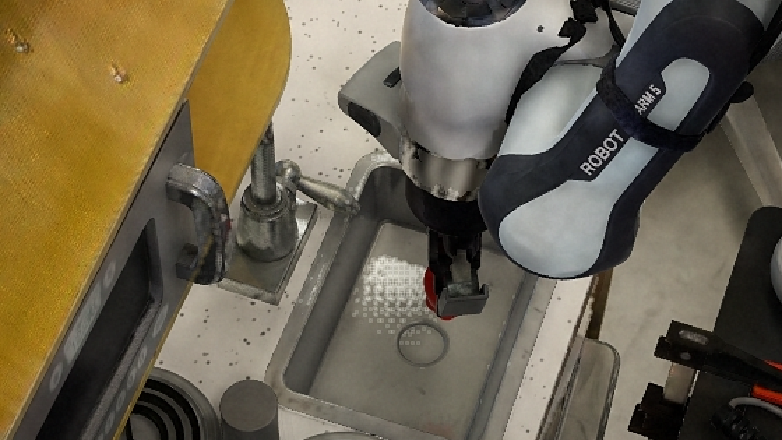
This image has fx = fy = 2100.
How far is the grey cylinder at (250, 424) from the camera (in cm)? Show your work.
Real span ≈ 4.0 cm
Edges: (222, 427), (277, 423)
Apparent span = √((277 - 222)² + (427 - 423)²) = 55 px
Depth = focal length · real span / apparent span = 2100 · 4.0 / 55 = 152.7 cm
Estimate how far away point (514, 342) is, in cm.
162.1
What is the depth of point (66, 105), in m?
1.203
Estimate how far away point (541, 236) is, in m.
1.250
